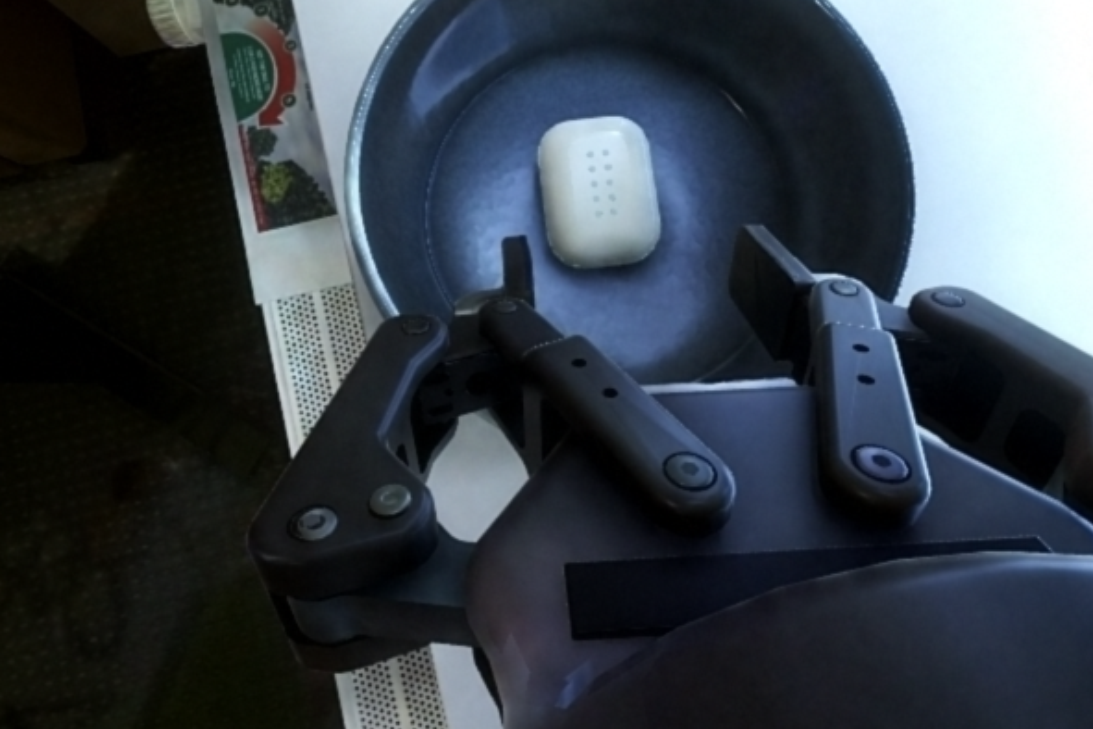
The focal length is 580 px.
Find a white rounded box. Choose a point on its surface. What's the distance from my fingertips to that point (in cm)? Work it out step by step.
Where the fingertips would meet: at (628, 253), depth ≈ 17.1 cm
White rounded box: at (607, 171), depth ≈ 22.7 cm
Forward = object depth - fingertip depth = 22.7 - 17.1 = 5.6 cm
Right of the fingertips ≈ 0.2 cm
Down from the fingertips ≈ -3.8 cm
Distance = sqrt(forward^2 + right^2 + down^2) = sqrt(5.6^2 + 0.2^2 + (-3.8)^2) = 6.8 cm
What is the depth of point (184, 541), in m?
0.984
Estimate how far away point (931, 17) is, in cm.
26.7
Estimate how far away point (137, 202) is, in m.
1.047
